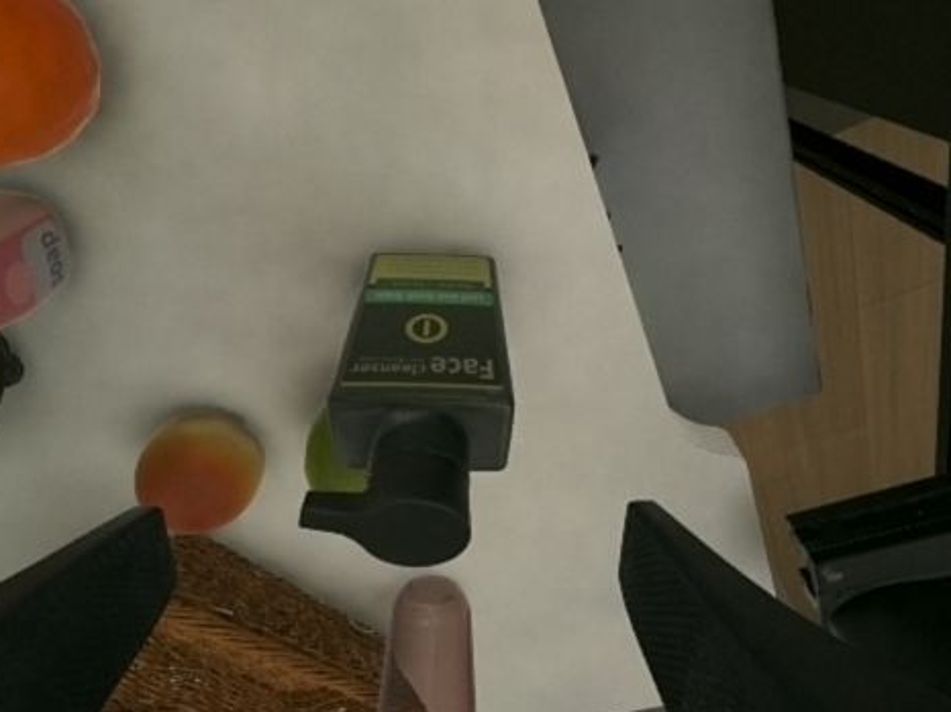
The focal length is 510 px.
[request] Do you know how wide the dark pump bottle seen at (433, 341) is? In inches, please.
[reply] About 2.4in across.
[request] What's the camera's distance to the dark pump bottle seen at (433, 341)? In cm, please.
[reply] Depth: 18.4cm.
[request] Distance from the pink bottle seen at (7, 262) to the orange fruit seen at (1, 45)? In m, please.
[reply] Looks like 0.089m.
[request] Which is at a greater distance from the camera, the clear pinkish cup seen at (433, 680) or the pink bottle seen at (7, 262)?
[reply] The clear pinkish cup is more distant.
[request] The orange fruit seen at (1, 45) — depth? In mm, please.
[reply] 146mm from the camera.
